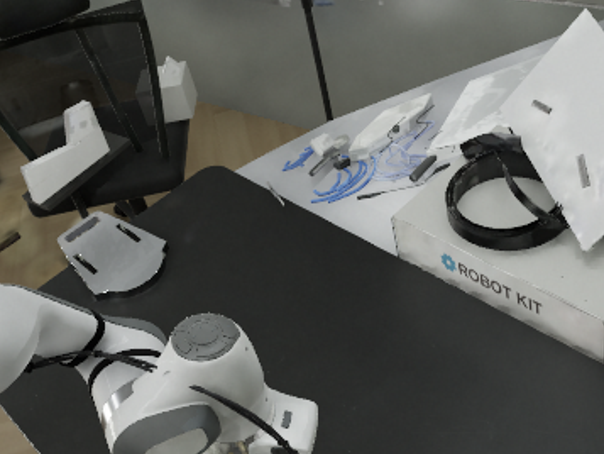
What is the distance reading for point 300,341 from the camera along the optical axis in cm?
141.8

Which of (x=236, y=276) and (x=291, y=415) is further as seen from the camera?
(x=236, y=276)

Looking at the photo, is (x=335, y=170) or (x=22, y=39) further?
(x=22, y=39)

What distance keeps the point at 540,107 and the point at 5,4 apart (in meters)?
1.344

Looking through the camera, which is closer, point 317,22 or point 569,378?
point 569,378

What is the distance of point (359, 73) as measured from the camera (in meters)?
2.788

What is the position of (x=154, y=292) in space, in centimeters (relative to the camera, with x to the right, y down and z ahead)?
(-29.1, 12.8, 158.6)

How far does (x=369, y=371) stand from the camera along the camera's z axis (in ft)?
4.399

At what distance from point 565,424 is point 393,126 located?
79.7cm

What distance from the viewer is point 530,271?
1.310 m

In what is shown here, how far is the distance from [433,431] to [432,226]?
363mm

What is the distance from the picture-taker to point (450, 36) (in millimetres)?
2439

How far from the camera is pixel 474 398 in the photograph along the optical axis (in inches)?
49.76

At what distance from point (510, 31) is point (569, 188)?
3.635ft

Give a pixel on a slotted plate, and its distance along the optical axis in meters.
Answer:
[139, 273], 1.605 meters

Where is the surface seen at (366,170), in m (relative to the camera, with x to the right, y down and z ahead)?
(0.141, -0.125, 1.755)

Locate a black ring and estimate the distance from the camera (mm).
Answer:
[484, 148], 1480 mm

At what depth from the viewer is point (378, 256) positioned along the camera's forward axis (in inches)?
60.20

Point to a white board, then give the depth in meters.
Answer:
(579,92), 1.355 meters

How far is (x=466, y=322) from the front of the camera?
1373 millimetres
